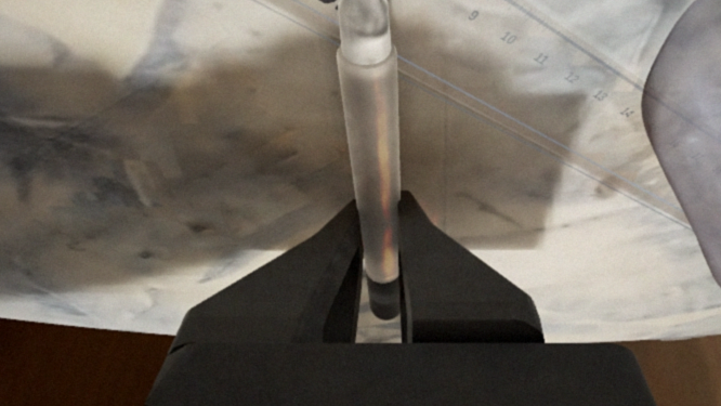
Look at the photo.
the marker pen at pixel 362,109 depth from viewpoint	11 centimeters
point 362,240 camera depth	16 centimeters
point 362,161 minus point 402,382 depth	5 centimeters
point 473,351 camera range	8 centimeters
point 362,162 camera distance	12 centimeters
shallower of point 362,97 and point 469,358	Point 469,358
